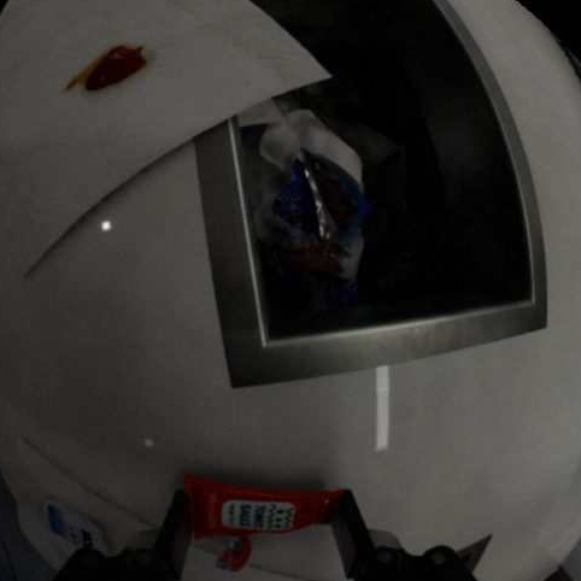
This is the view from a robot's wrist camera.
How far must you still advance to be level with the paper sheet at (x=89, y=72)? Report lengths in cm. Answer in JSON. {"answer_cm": 0.8}
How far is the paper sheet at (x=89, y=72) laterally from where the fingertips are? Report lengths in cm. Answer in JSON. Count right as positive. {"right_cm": -9.5}
